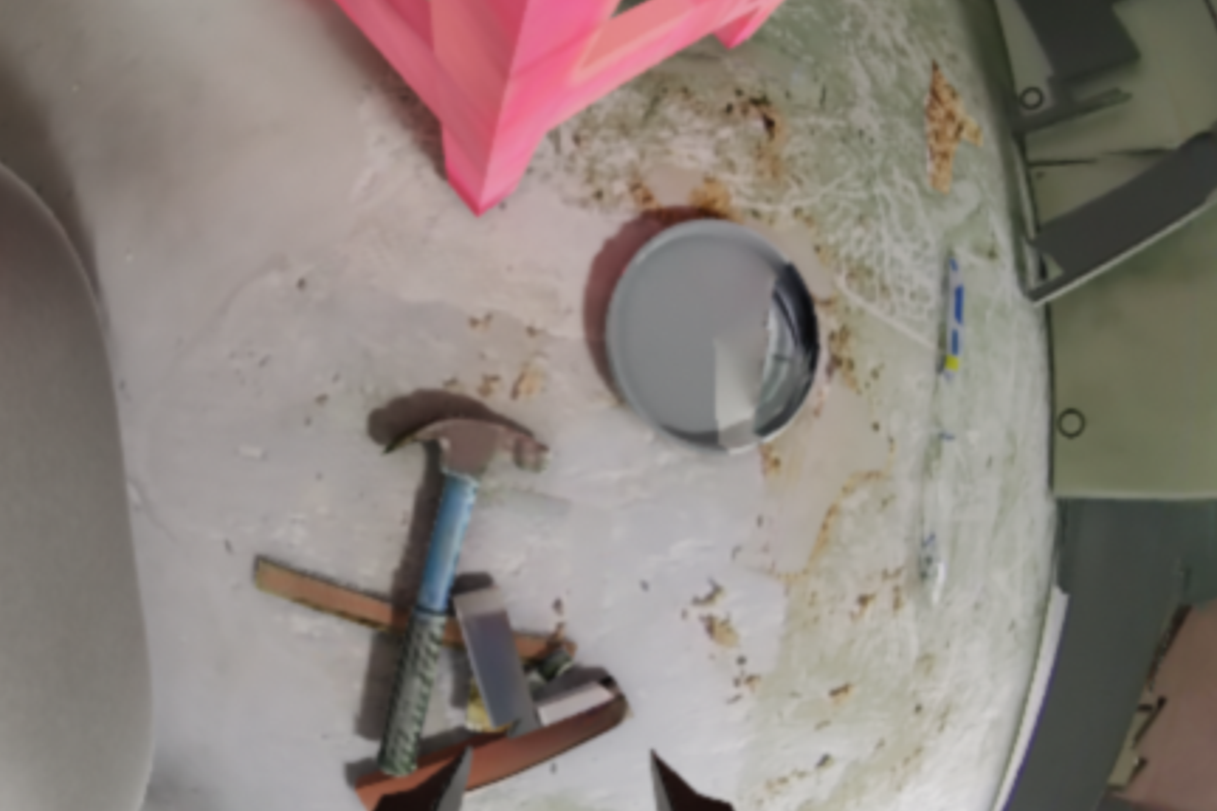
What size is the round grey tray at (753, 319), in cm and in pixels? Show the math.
Physical span ≈ 17.5 cm
Edge pixels: (634, 257), (794, 417)
Apparent span = √((794 − 634)² + (417 − 257)²) = 226 px
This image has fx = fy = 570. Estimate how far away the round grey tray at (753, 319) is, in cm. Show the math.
Distance = focal length × physical span ÷ apparent span = 570 × 17.5 ÷ 226 = 44.1 cm
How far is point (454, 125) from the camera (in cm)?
29.3
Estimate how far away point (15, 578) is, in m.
0.145
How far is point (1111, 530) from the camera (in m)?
0.494
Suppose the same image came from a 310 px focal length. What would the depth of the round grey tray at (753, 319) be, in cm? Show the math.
Distance = focal length × physical span ÷ apparent span = 310 × 17.5 ÷ 226 = 24.0 cm
